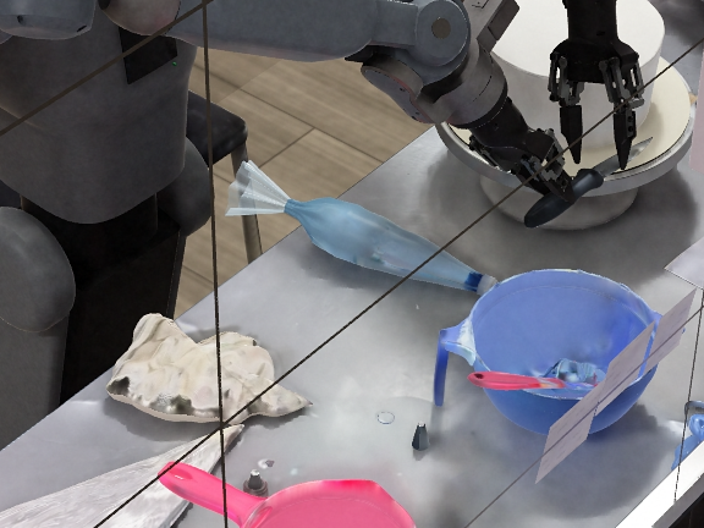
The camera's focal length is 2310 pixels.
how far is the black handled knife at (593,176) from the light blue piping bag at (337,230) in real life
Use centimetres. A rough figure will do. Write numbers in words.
Thirty-two centimetres.
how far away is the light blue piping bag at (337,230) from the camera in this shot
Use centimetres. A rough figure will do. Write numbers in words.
Two hundred fifty-two centimetres.
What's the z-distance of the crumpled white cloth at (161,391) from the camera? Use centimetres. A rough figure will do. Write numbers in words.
Two hundred thirty-six centimetres.
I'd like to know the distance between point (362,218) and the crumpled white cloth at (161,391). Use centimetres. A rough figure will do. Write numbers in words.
Thirty-two centimetres.
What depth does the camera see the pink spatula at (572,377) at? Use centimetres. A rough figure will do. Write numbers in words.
Two hundred thirty-four centimetres.
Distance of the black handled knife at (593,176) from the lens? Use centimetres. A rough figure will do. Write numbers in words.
Two hundred thirty-four centimetres.
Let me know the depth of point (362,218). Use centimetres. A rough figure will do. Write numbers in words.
Two hundred fifty-three centimetres.
